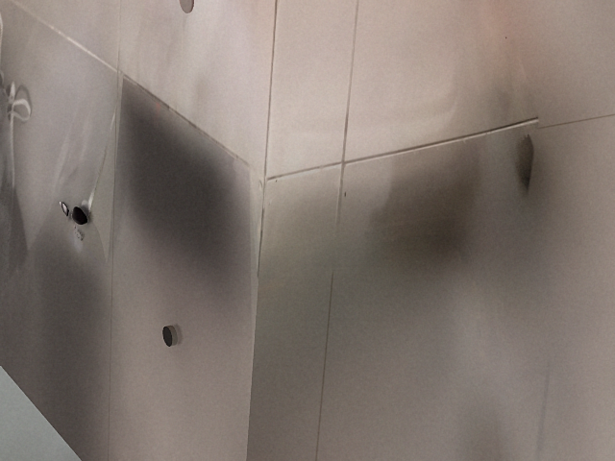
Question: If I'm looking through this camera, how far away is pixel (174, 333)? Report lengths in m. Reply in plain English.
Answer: From the viewpoint of this photo, pixel (174, 333) is 2.99 metres away.

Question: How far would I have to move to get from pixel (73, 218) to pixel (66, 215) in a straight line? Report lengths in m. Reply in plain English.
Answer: Pixel (73, 218) and pixel (66, 215) are 0.08 metres apart.

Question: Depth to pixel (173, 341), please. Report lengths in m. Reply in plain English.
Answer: Along the camera's viewing axis, pixel (173, 341) is 2.99 metres out.

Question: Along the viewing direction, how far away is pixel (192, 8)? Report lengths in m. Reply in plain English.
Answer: Looking through the camera, pixel (192, 8) is about 2.72 metres away.

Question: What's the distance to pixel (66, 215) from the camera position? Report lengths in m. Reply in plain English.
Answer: The scene depth at pixel (66, 215) is 3.35 metres.

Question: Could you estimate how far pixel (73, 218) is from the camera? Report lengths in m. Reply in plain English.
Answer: Pixel (73, 218) has a depth from the camera of 3.27 metres.

